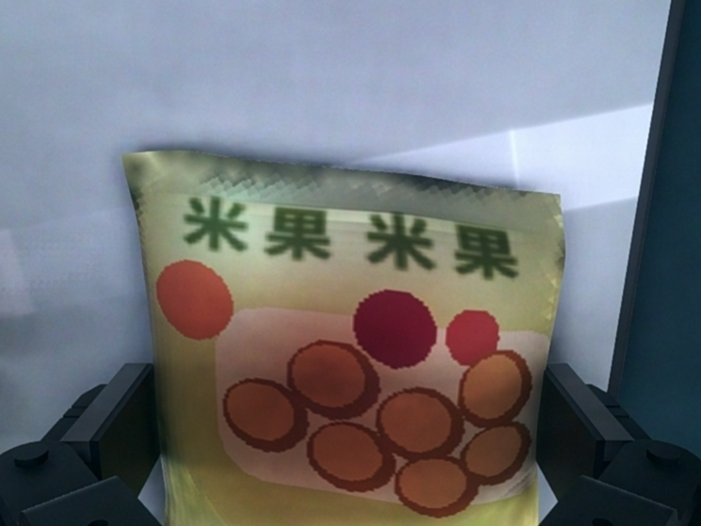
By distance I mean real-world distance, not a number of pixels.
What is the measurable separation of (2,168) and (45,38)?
3.0 cm

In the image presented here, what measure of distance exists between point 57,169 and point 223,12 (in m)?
0.051

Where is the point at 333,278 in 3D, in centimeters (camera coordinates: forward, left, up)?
(12.2, 0.3, -0.3)

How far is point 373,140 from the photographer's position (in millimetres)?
138

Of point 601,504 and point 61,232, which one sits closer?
point 601,504

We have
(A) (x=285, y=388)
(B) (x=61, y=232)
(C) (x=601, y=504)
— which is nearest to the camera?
(C) (x=601, y=504)

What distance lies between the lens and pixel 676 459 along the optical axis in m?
0.098

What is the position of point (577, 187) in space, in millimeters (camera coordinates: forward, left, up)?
(141, -51, 17)

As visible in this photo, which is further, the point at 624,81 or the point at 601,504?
the point at 624,81

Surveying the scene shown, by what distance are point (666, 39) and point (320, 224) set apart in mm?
84

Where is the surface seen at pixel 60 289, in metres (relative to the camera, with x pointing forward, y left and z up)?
(0.145, 0.067, -0.006)

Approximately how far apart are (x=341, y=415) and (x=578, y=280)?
65 mm

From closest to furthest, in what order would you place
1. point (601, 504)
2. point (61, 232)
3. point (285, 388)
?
1. point (601, 504)
2. point (285, 388)
3. point (61, 232)

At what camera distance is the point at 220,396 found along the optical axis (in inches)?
4.94

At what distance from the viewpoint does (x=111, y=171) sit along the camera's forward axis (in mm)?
139

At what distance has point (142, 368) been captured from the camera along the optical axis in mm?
136

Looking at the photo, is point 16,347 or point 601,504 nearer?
point 601,504

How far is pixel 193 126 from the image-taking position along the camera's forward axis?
13.7 centimetres

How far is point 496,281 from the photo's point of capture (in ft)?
0.411

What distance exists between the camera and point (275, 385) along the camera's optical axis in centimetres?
12.2

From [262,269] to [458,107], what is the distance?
0.056 metres

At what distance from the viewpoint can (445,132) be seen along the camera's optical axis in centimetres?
13.8

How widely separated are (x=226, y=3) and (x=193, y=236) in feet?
0.163
